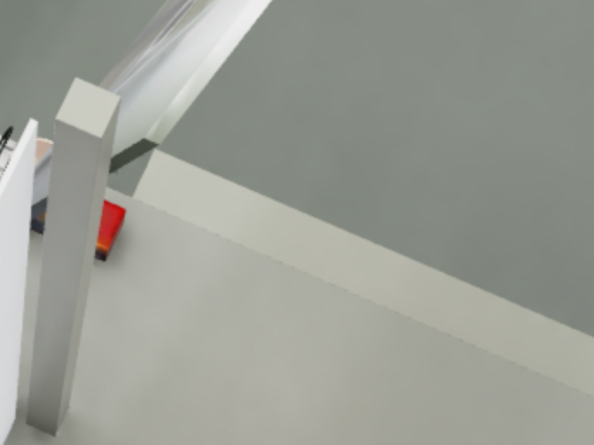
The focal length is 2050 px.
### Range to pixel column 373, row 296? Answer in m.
~2.6 meters.

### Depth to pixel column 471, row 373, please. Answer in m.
~2.6 meters.

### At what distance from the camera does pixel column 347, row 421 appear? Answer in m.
~2.5 meters.

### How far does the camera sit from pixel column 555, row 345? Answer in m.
~2.6 meters.

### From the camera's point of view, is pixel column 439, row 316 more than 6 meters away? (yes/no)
No.

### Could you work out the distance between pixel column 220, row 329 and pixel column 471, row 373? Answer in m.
~0.3 meters.

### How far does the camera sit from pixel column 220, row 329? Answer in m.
~2.6 meters.

